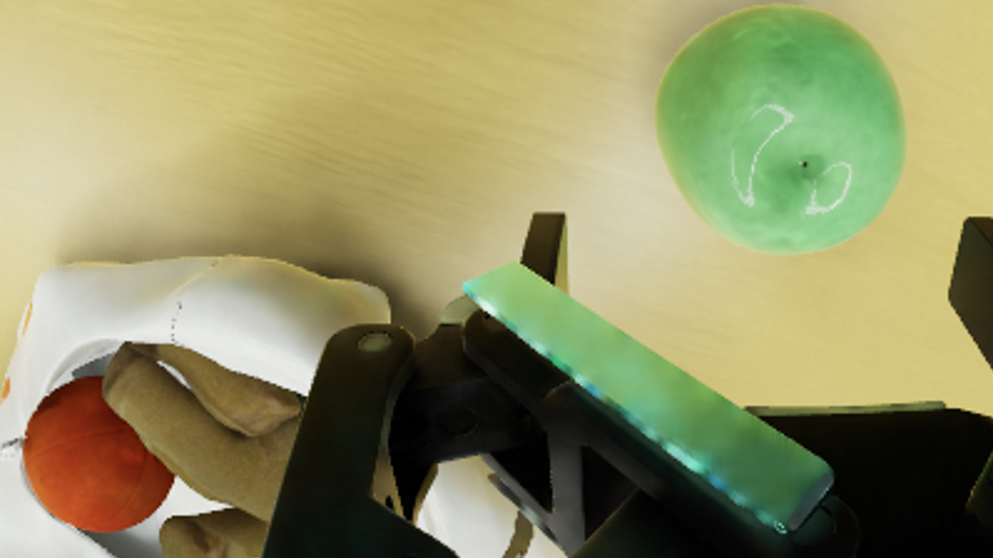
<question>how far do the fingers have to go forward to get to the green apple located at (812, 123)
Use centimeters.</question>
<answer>The forward offset of the green apple located at (812, 123) from the gripper's fingertips along the gripper's axis is 4.6 cm.</answer>
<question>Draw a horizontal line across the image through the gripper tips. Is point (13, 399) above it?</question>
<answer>No.</answer>
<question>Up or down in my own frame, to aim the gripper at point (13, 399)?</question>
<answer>To aim directly at point (13, 399), the end effector must shift, in its own frame, down.</answer>
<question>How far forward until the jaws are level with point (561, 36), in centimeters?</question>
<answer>In the pointing direction, the distance still to close between the jaws and point (561, 36) is 12.0 cm.</answer>
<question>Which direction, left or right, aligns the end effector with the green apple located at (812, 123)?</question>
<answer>The lateral correction needed for the green apple located at (812, 123) is to the right.</answer>
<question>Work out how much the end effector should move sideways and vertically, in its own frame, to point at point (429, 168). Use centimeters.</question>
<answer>The in-plane displacement from the gripper axis to point (429, 168) amounts to 10.6 cm to the left and 3.6 cm down.</answer>
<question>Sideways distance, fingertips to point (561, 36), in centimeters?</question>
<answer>Laterally, point (561, 36) lies away from the gripper tips by 5.3 cm to the left.</answer>
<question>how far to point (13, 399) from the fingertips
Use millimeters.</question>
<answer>The distance from the fingertips to point (13, 399) is 382 mm.</answer>
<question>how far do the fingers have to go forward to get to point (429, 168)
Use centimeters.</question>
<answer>To be level with point (429, 168), the gripper must still advance 12.1 cm.</answer>
